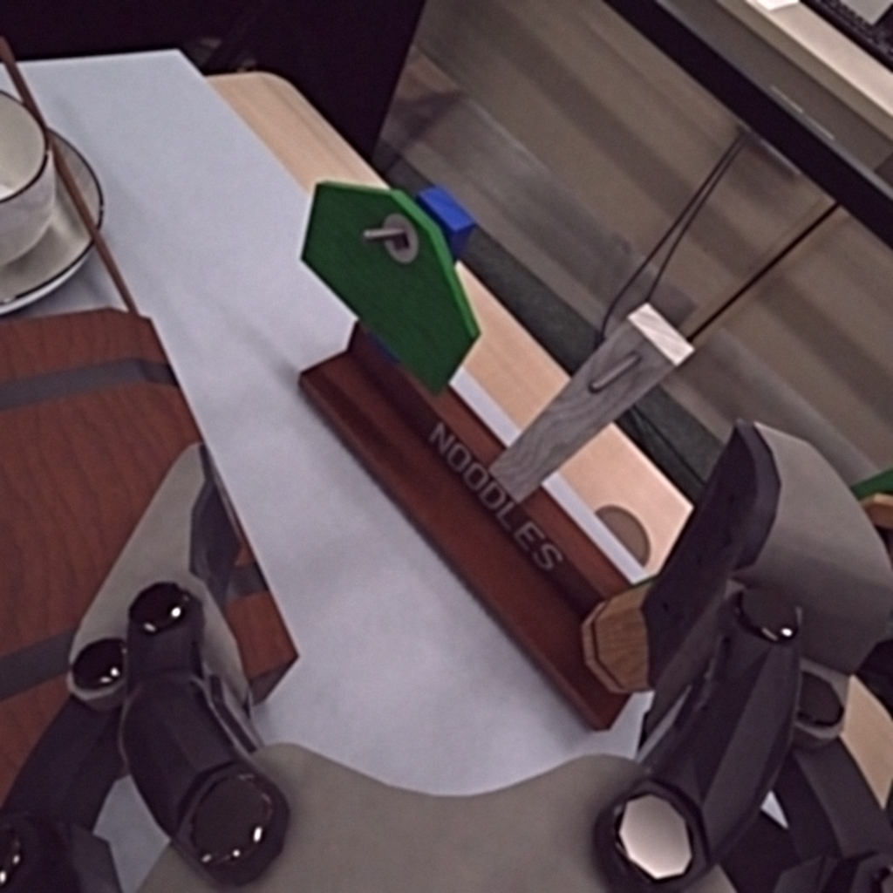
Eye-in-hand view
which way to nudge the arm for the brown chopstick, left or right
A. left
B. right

A.

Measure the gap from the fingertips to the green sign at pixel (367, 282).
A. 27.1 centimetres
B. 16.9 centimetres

B.

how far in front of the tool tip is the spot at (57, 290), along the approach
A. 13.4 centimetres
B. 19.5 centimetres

B.

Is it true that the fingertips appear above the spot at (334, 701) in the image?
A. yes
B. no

A.

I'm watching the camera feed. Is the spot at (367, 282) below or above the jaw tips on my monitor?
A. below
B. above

B.

